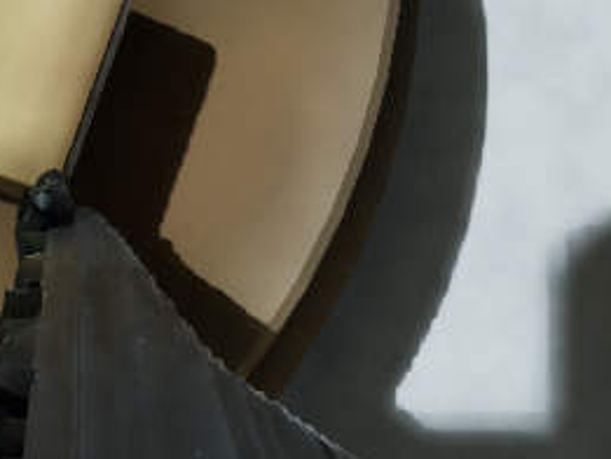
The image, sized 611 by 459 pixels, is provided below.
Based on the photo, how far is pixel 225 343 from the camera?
0.098 m

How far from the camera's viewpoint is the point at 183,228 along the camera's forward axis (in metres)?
0.097

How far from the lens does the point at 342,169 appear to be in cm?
9.9

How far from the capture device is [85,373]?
0.173ft

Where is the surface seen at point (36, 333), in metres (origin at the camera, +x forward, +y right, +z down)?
(0.058, -0.011, 0.004)

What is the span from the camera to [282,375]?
0.373 feet

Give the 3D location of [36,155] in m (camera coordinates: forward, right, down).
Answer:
(0.082, -0.016, -0.004)

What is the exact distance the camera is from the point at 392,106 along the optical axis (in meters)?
0.116

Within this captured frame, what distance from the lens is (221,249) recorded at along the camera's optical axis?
9.8 cm

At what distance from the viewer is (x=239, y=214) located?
0.098 meters

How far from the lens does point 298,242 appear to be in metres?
0.099

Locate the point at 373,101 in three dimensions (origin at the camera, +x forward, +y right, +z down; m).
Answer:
(0.100, 0.005, -0.009)
